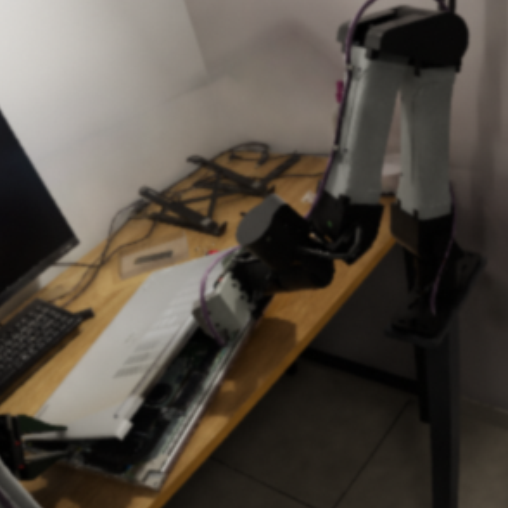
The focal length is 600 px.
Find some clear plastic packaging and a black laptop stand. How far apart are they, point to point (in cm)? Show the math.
Clear plastic packaging: pixel (180, 244), depth ≈ 115.9 cm
Black laptop stand: pixel (190, 216), depth ≈ 117.1 cm
Gap in the image plane ≈ 6.0 cm
Depth gap = 117.1 − 115.9 = 1.2 cm
Straight-line distance = √(gap in the image plane² + depth gap²) = √(6.0² + 1.2²) = 6.1 cm
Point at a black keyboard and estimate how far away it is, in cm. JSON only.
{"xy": [25, 353], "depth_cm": 96.8}
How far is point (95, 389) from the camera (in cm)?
78.4
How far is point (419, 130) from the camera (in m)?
0.660
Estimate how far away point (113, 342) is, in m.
0.888
